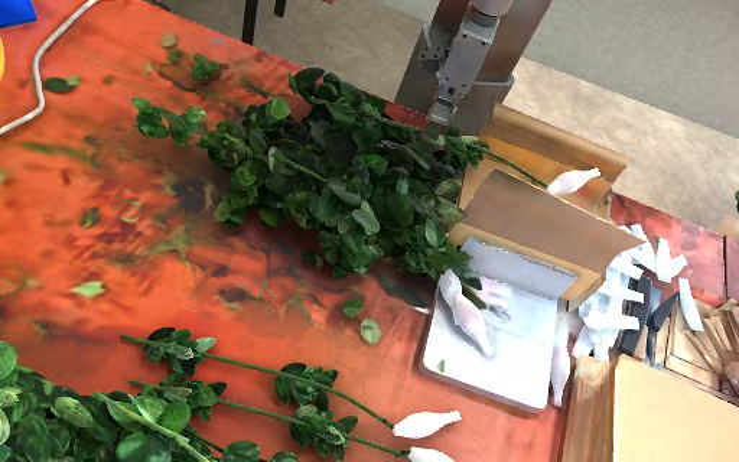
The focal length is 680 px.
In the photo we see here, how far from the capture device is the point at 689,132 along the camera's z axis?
101.35 inches

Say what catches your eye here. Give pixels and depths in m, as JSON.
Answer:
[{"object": "white strip", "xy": [634, 296], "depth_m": 0.991}, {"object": "leafy green stem", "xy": [462, 153], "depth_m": 0.946}]

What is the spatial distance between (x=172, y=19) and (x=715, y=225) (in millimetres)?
1976

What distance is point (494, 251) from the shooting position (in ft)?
3.022

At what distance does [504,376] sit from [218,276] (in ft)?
1.310

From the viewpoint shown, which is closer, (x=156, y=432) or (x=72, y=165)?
(x=156, y=432)

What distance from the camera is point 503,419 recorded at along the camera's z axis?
2.895 feet

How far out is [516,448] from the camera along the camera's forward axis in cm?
86.6

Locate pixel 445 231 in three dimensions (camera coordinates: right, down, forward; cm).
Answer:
(10.1, 0.1, 90.5)

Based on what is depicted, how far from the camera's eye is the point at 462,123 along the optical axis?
3.915 ft

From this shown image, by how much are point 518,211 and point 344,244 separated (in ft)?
0.757

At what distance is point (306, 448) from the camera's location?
804 mm

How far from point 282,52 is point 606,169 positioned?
1.554m

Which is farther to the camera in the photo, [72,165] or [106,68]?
[106,68]

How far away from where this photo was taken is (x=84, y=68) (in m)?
1.024

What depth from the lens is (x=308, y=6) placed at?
244.4cm

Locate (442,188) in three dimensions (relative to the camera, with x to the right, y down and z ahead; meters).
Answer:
(0.103, -0.060, 0.956)

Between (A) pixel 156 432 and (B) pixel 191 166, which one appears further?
(B) pixel 191 166
